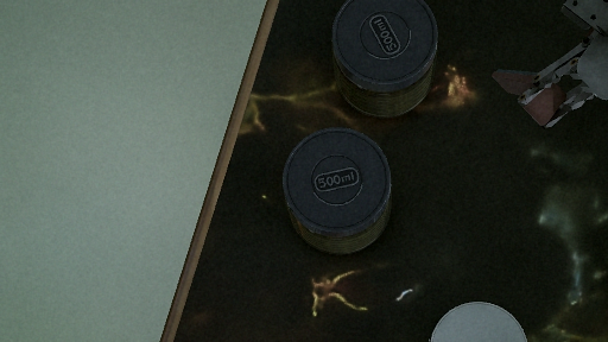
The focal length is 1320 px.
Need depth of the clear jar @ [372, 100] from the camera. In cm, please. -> 113.6 centimeters
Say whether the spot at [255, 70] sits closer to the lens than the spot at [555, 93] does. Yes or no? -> yes
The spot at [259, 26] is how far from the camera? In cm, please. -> 47.7 centimeters
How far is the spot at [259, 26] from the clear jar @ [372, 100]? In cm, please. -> 66.4 centimeters
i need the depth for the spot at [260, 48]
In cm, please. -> 48.7 centimeters
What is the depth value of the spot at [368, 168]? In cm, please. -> 107.5 centimeters
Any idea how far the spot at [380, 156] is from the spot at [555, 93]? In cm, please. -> 17.1 centimeters
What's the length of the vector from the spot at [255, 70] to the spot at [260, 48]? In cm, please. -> 0.9 centimeters
